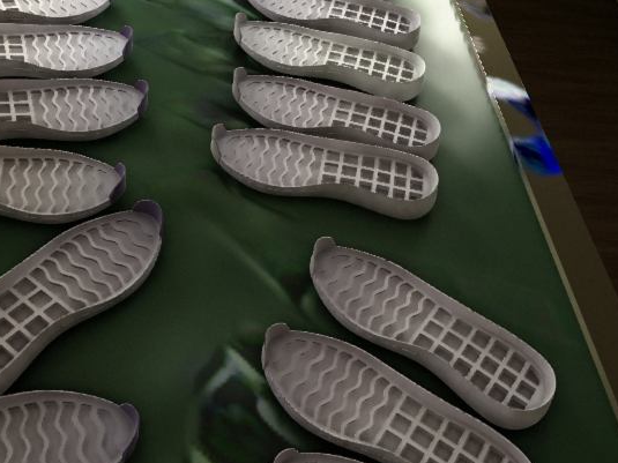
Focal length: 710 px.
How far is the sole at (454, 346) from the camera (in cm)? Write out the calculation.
Physical size: about 22.6 cm
Opposite edges: (313, 255), (548, 408)
Size in the image = sqrt((548 - 313)^2 + (408 - 255)^2) = 280 px
Distance from the camera = focal length * physical size / size in the image = 710 * 22.6 / 280 = 57.3 cm
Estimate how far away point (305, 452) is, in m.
0.525
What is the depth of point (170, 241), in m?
0.631
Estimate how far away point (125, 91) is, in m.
0.730
